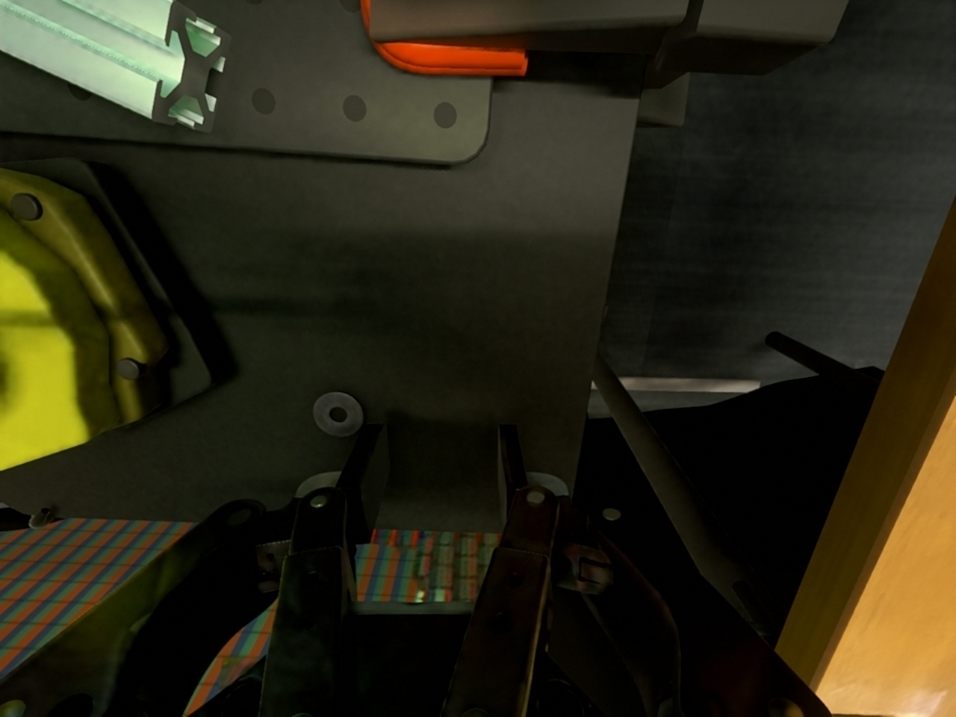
* **lateral move to align with the washer (m):** left: 0.041
* **pixel (x=363, y=262) distance from fingertips (m):** 0.070
* **the washer depth value (m):** 0.167
